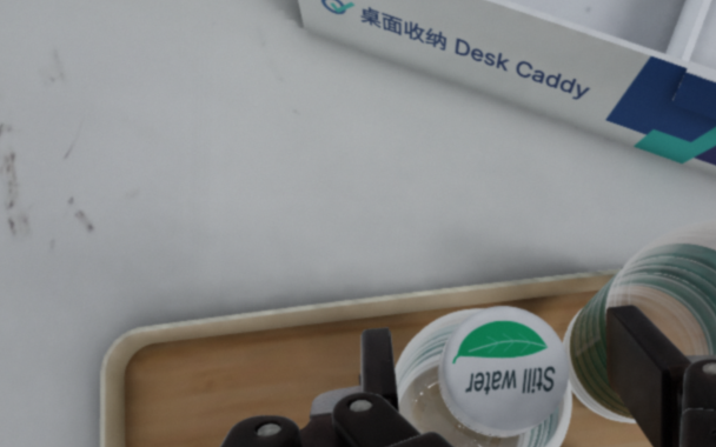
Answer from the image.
Camera-to-point (453,162) range? No need to be exact. Spell it out. forty-two centimetres
Point (353,187) — depth? No need to be exact. Spell it out. forty-two centimetres
Any idea how far point (453,162) is from point (488,21)? No need to be exact. Spell it out. eight centimetres
Say the depth of point (488,21). No need to be exact. Spell it out. thirty-seven centimetres
In this picture, how far from the camera is point (152,362)? No need to be exact. Spell it out. thirty-nine centimetres
Between point (353,187) and point (708,147), how far is it? No need to be exact. Spell it out. eighteen centimetres
